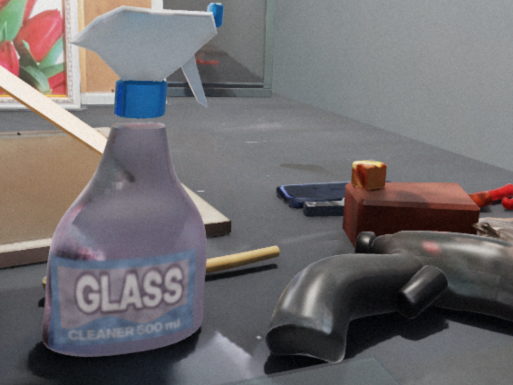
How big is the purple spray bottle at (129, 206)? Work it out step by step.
True size ≈ 14.1 cm
Endpoints: (120, 354), (135, 121)
Size in the image = √((135 - 120)² + (354 - 121)²) = 233 px
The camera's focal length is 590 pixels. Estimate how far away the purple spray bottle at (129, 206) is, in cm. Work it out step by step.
Depth = focal length · true size / size in the image = 590 · 14.1 / 233 = 35.7 cm
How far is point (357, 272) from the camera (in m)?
0.38
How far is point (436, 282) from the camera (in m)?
0.41
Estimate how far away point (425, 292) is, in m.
0.40
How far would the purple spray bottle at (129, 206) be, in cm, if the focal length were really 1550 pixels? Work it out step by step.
Depth = focal length · true size / size in the image = 1550 · 14.1 / 233 = 93.8 cm
